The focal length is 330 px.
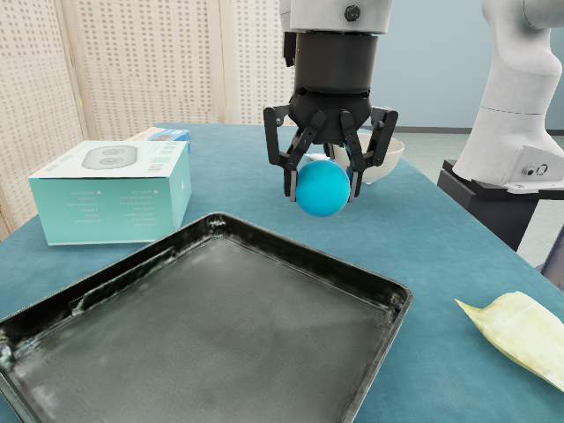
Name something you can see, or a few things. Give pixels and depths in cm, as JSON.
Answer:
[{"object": "blue ball", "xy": [320, 178], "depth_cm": 34.4}, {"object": "yellow snack bag", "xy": [522, 325], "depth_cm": 29.6}]

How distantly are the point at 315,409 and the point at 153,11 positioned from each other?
1192mm

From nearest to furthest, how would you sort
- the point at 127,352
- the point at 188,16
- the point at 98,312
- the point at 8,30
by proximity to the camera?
the point at 127,352 < the point at 98,312 < the point at 8,30 < the point at 188,16

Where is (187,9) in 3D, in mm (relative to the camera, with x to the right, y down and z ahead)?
(-301, -643, 1045)

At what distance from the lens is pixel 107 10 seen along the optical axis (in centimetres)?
102.8

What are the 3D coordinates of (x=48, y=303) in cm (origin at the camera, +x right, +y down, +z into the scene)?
(-21.6, 8.5, 30.3)

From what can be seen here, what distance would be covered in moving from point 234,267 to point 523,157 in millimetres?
582

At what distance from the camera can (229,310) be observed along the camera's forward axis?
0.34 m

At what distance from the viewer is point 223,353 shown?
294mm

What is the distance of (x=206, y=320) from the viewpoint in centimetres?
32.9

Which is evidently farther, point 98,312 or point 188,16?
point 188,16

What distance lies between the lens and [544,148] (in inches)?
24.47

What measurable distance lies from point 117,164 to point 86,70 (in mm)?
880

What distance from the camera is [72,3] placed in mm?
1013

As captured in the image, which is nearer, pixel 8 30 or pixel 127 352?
pixel 127 352

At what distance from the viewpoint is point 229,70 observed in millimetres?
1133

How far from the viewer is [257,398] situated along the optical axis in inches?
10.20

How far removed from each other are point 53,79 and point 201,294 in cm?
98.5
